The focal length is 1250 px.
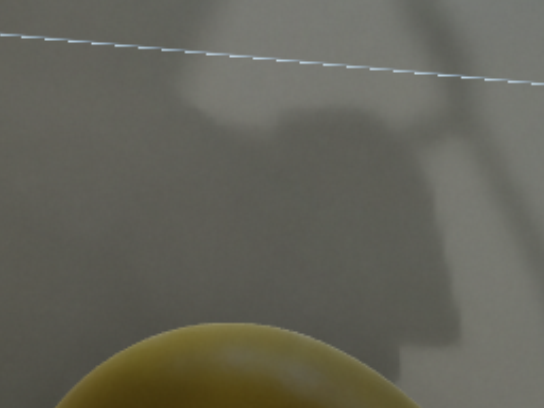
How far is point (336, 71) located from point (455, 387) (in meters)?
0.075

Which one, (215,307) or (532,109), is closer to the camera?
(215,307)

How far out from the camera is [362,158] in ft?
0.902

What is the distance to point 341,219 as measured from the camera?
0.884ft

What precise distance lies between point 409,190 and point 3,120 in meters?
0.090

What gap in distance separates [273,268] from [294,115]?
0.036 m

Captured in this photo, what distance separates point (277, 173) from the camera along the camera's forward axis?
27.2 centimetres

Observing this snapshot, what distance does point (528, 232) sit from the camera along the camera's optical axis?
27.2cm

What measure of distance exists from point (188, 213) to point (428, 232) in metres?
0.051

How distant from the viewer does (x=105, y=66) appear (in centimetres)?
27.8

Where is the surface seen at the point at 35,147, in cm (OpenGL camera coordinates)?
(-5.1, 1.2, -27.0)

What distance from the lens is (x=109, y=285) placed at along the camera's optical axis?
0.260m

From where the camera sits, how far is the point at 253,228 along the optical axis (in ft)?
0.876

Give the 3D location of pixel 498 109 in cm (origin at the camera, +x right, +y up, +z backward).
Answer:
(5.1, 2.1, -28.2)

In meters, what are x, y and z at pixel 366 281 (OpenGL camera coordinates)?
(0.020, -0.016, -0.265)

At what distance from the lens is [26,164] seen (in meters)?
0.268

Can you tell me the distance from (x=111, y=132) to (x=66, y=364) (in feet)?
0.169

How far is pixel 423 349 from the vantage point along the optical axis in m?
0.260
